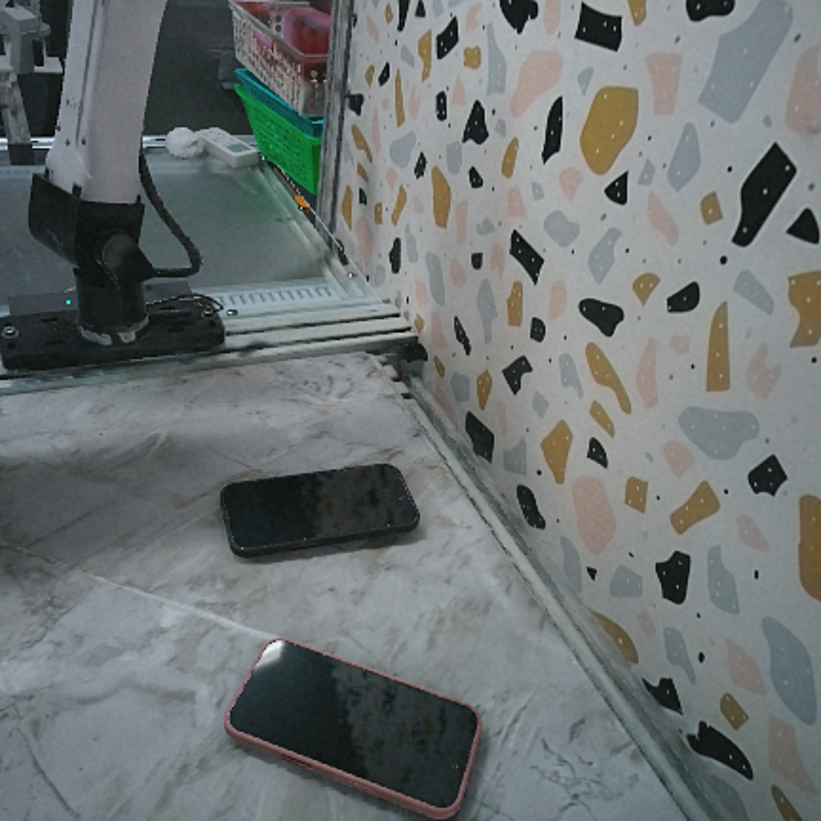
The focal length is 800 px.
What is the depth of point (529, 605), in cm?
59.8
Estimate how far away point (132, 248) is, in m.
0.676
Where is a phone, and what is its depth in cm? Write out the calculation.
Position in the image: (286, 692)
Edge pixels: (247, 680), (469, 763)
Apparent span = √((469 − 247)² + (763 − 680)²) = 237 px
Actual span ≈ 14.6 cm
Depth = focal length × actual span / apparent span = 800 × 14.6 / 237 = 49.3 cm
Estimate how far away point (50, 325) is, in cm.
75.0
